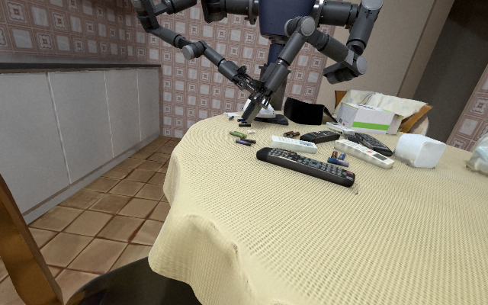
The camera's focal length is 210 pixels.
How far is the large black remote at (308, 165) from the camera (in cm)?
42.8
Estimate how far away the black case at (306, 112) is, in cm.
89.1
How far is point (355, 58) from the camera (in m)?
0.822
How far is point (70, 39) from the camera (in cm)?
173.7
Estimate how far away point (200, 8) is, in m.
2.246
